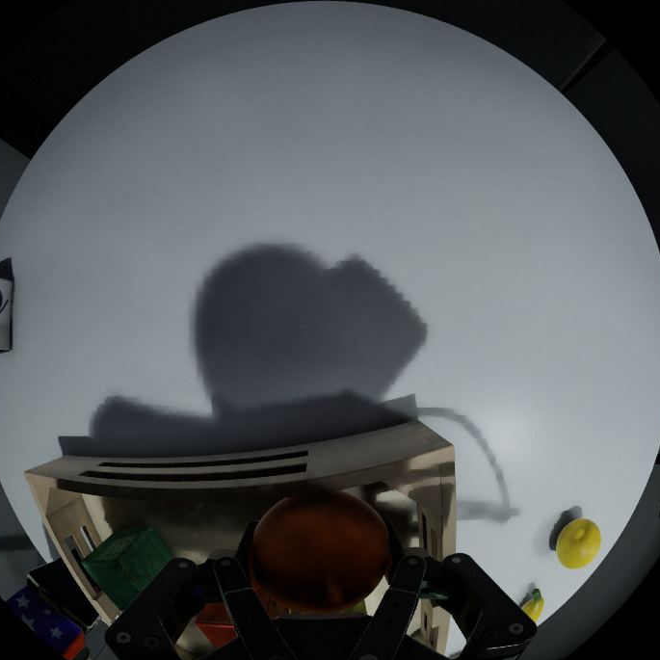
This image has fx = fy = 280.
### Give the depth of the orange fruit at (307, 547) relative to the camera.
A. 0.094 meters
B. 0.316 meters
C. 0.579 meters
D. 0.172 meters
A. 0.094 meters

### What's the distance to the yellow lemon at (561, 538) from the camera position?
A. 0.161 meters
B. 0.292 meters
A. 0.161 meters

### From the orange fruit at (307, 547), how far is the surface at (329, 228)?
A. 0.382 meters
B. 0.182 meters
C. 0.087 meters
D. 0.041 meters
B. 0.182 meters

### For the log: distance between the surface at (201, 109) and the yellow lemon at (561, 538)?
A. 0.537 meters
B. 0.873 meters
A. 0.537 meters

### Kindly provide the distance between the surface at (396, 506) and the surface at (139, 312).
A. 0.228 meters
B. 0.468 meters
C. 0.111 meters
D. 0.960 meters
A. 0.228 meters

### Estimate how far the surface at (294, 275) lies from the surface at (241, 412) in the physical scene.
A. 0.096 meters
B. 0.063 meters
A. 0.096 meters

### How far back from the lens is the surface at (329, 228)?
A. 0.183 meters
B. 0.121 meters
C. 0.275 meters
A. 0.183 meters

